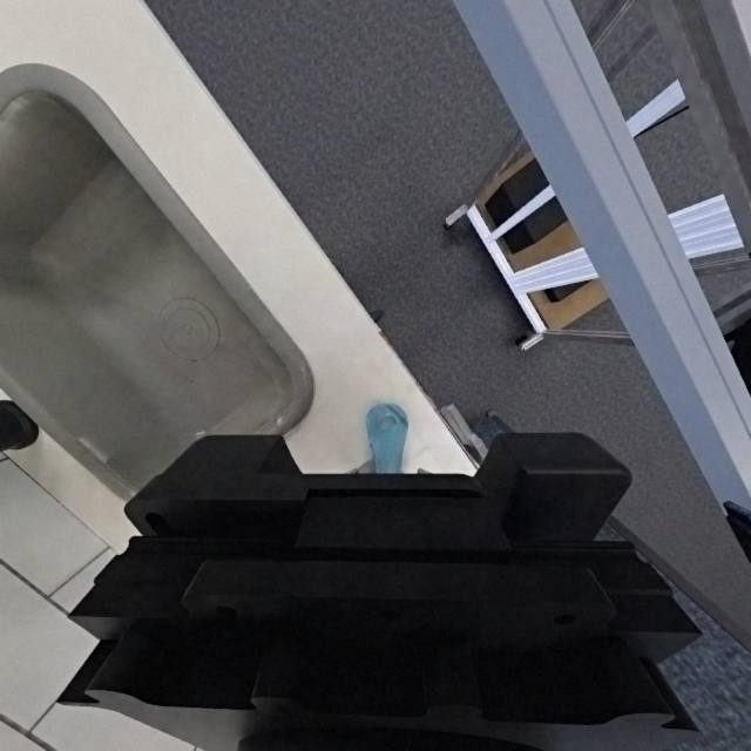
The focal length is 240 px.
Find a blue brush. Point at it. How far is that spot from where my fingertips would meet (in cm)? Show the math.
Where the fingertips would meet: pixel (387, 475), depth ≈ 15.5 cm
Blue brush: pixel (381, 447), depth ≈ 15.8 cm
Forward = object depth - fingertip depth = 15.8 - 15.5 = 0.3 cm
Right of the fingertips ≈ -0.4 cm
Down from the fingertips ≈ -1.6 cm
Straight-line distance = √(forward² + right² + down²) = √(0.3² + (-0.4)² + (-1.6)²) = 1.7 cm
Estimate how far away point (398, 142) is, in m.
0.70
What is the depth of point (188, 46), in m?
0.67
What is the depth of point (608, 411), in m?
0.86
